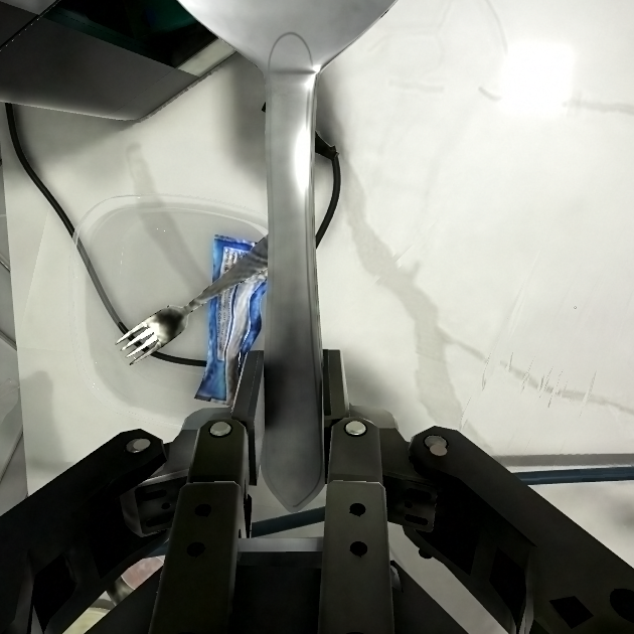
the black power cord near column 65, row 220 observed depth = 434mm.
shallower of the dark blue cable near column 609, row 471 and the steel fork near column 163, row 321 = The dark blue cable.
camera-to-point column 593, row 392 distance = 392mm.
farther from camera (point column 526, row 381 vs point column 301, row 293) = Point column 526, row 381.
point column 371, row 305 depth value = 408mm.
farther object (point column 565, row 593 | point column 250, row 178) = Point column 250, row 178.
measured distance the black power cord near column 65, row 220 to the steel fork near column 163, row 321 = 108mm.
